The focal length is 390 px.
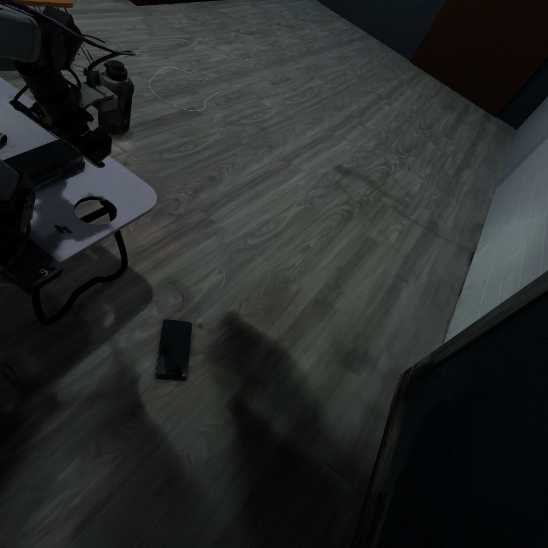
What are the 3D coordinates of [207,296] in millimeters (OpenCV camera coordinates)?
(-187, 64, 1090)

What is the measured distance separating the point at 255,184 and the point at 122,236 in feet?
1.865

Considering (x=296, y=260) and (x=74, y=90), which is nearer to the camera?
(x=74, y=90)

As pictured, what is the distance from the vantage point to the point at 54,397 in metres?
0.802

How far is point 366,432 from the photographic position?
1.007 metres

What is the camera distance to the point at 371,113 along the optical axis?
2.300 metres

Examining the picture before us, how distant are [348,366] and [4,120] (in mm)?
1063

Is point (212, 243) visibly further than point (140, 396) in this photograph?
Yes

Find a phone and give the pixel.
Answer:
[172,337]

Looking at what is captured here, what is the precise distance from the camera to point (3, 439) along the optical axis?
729mm

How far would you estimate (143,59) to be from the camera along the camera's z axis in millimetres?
1755

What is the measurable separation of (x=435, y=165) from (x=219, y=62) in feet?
4.264

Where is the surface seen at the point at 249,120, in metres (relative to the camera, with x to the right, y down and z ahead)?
(-0.111, -0.701, 1.761)

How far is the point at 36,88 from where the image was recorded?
609 mm

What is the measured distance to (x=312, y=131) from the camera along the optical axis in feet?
6.249

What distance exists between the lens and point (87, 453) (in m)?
0.763

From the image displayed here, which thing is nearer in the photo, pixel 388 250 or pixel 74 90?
pixel 74 90

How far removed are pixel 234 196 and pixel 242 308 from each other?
1.579ft
